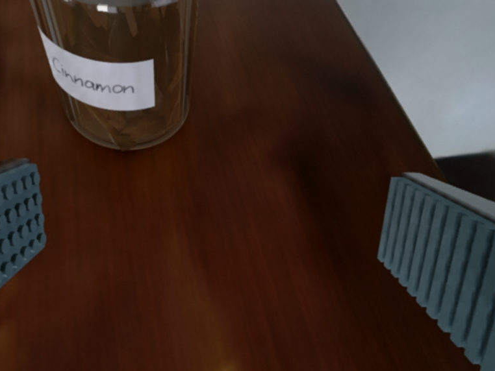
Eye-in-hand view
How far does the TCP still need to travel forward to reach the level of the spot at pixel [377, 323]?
6.0 centimeters
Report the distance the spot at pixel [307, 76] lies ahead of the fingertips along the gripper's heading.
18.9 centimeters
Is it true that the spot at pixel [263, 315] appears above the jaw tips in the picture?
nope
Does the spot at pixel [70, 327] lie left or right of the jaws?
left
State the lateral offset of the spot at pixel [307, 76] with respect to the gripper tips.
6.4 centimeters right
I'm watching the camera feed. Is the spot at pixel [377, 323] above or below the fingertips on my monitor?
below
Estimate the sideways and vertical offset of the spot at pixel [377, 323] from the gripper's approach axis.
8.0 centimeters right and 8.4 centimeters down
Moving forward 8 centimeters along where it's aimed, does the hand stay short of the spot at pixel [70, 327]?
nope
